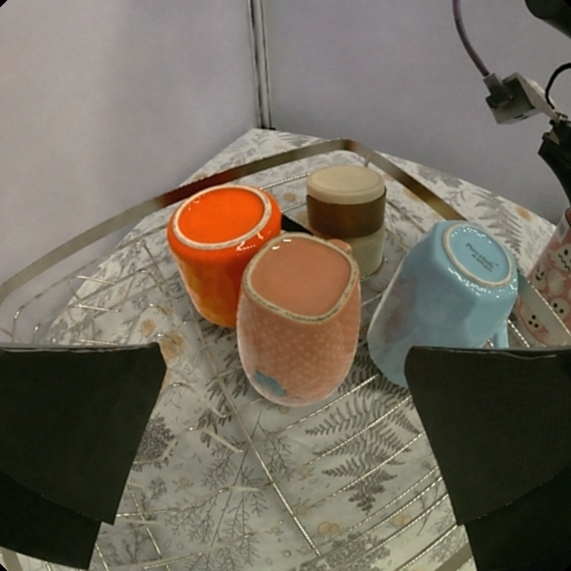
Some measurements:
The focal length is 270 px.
(1) What is the depth value of the metal wire dish rack seen at x=283, y=500?
[a] 3.8 inches
[b] 5.8 inches
Solution: b
(2) distance camera the point at x=287, y=455
[a] 16.0 inches
[b] 7.5 inches
[c] 34.3 inches
[d] 3.5 inches
Solution: b
(3) Is the light blue cup seen at x=475, y=268 nearer than 2.6 inches to the camera or not?
[a] No
[b] Yes
Solution: a
(4) Camera-to-salmon pink cup seen at x=319, y=318 range?
[a] 2.0 inches
[b] 4.3 inches
Solution: b
(5) I'd like the distance from the camera to the point at x=451, y=469.
[a] 1.0 inches
[b] 2.1 inches
Solution: b
